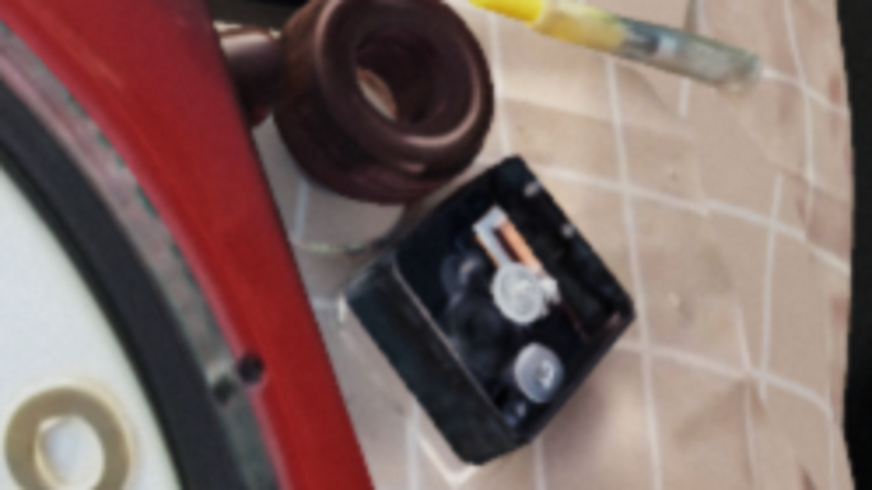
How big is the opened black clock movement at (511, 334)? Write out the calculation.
Actual size ≈ 6.0 cm
Edge pixels: (420, 219), (564, 401)
Size in pixels = √((564 - 420)² + (401 - 219)²) = 232 px
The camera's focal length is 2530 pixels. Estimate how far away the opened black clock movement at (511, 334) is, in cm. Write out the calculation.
Distance from the camera = focal length × actual size / size in pixels = 2530 × 6.0 / 232 = 65.4 cm
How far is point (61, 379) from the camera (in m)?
0.529
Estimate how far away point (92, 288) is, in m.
0.538
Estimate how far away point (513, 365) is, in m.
0.662
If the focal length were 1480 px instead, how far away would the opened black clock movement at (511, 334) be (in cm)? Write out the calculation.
Distance from the camera = focal length × actual size / size in pixels = 1480 × 6.0 / 232 = 38.3 cm
